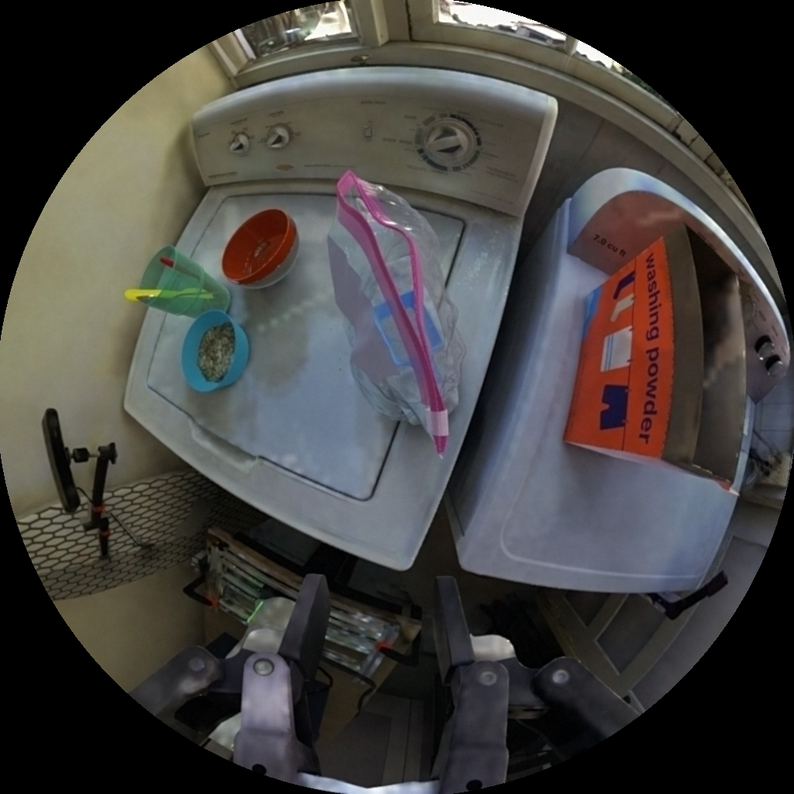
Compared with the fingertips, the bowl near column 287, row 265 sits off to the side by 13.8 cm left.
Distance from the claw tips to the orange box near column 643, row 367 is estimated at 28.2 cm.
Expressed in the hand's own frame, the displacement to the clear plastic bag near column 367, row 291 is 1.2 cm left, 12.3 cm up and 9.5 cm forward.
